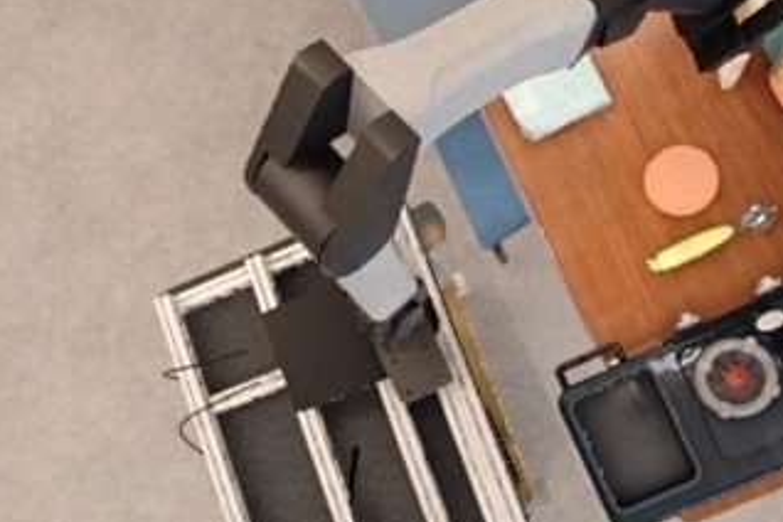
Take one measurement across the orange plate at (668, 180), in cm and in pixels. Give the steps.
Real size ≈ 8.0 cm
Edges: (645, 179), (718, 179)
Size in the image = 718 − 645 = 73 px
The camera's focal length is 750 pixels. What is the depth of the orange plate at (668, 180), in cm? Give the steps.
Distance from the camera = focal length × real size ÷ size in the image = 750 × 8.0 ÷ 73 = 82.2 cm
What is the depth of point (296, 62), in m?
0.443
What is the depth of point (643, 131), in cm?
86.5
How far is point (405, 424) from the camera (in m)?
0.884
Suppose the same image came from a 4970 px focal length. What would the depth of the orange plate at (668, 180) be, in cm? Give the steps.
Distance from the camera = focal length × real size ÷ size in the image = 4970 × 8.0 ÷ 73 = 544.7 cm
